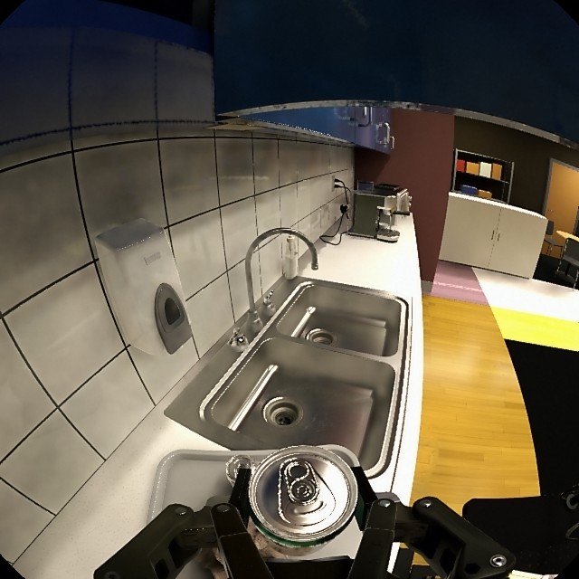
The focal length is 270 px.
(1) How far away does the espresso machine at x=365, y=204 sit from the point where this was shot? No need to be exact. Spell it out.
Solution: one hundred sixty centimetres
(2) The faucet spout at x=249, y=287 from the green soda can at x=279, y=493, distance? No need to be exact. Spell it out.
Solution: seventy-two centimetres
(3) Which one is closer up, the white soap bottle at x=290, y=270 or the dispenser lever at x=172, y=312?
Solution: the dispenser lever
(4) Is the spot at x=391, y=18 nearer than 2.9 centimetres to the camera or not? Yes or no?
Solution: no
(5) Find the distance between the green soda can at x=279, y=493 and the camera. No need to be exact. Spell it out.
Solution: ten centimetres
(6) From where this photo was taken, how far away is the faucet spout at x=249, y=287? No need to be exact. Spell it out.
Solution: eighty-one centimetres
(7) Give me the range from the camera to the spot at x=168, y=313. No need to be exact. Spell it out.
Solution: forty-seven centimetres
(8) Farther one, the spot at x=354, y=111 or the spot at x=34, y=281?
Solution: the spot at x=354, y=111
